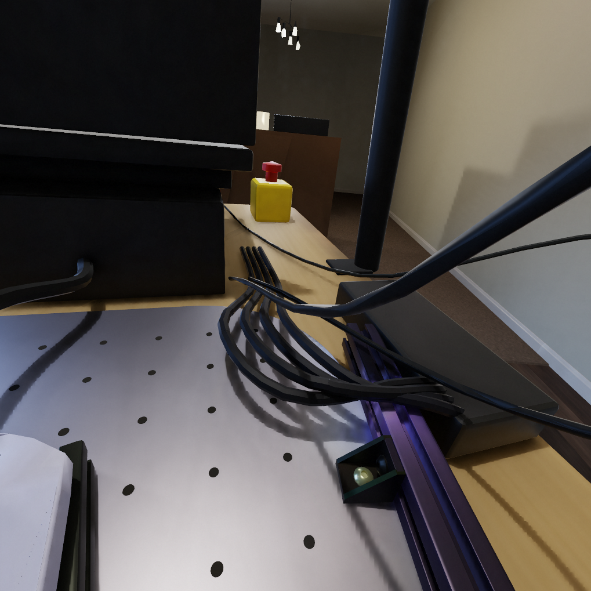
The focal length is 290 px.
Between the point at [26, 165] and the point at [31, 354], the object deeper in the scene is the point at [26, 165].
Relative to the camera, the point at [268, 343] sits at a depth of 25.3cm.
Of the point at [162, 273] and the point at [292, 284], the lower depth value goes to the point at [162, 273].
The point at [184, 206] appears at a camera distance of 27.2cm.
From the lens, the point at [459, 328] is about 25.1cm away.
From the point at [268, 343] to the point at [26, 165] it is 28.9cm.
